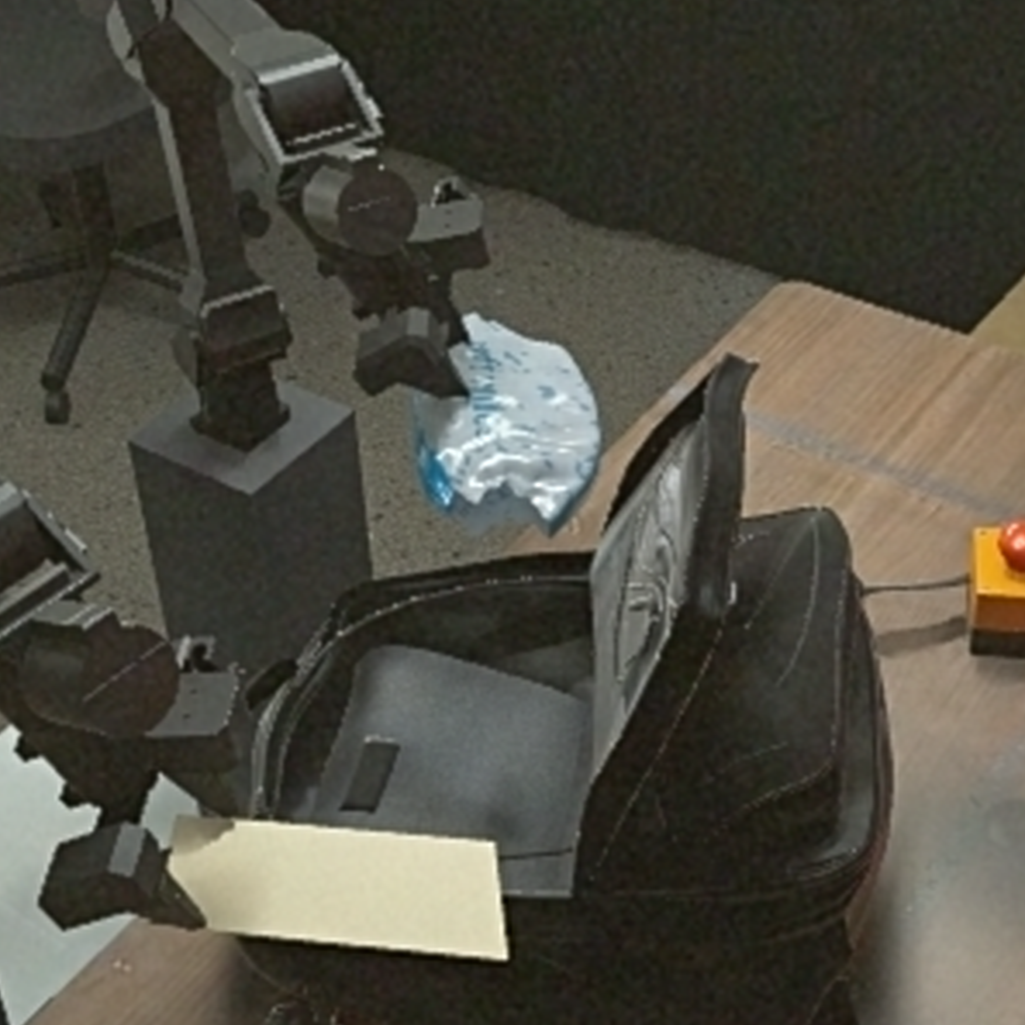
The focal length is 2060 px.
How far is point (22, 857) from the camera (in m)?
2.068
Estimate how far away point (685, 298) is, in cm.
349.1
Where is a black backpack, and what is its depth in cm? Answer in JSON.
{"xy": [584, 691], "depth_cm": 150.7}
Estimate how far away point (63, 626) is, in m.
1.023
